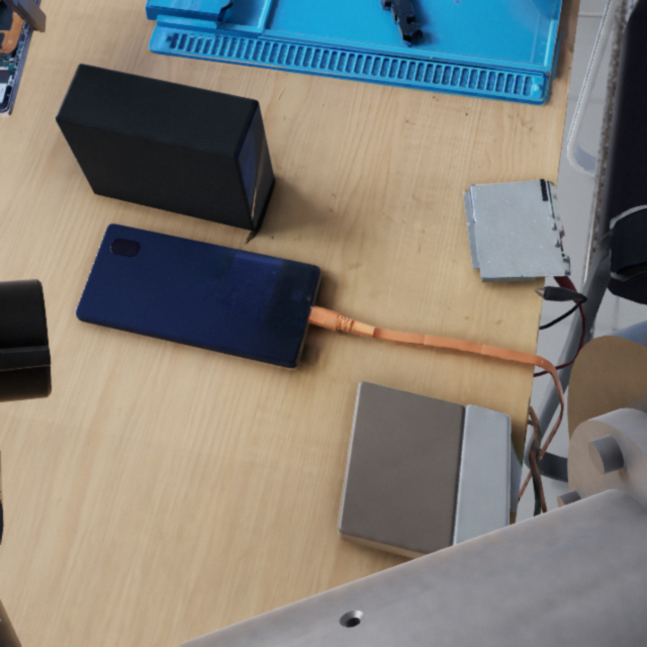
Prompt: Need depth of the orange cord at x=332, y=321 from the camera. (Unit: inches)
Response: 25.3 in

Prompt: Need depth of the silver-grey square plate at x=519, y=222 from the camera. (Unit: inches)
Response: 26.2 in

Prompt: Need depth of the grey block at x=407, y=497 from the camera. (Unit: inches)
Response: 22.7 in

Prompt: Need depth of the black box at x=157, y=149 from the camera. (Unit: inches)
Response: 24.4 in

